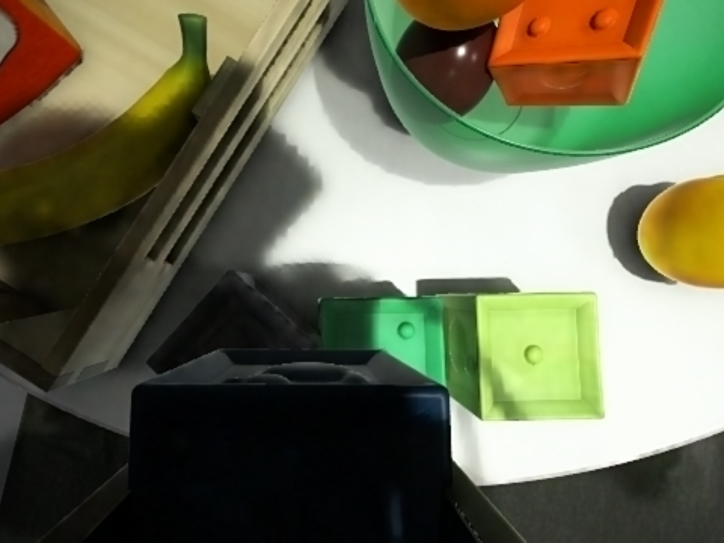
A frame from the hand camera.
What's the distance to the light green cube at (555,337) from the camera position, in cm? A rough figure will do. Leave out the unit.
17
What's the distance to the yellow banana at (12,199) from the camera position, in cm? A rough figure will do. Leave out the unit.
14
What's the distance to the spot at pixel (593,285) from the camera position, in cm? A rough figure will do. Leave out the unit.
23
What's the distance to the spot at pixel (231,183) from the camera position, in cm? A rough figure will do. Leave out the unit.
20
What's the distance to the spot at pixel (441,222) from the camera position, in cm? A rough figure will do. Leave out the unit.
22
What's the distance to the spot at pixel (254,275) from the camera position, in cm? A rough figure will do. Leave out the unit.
20
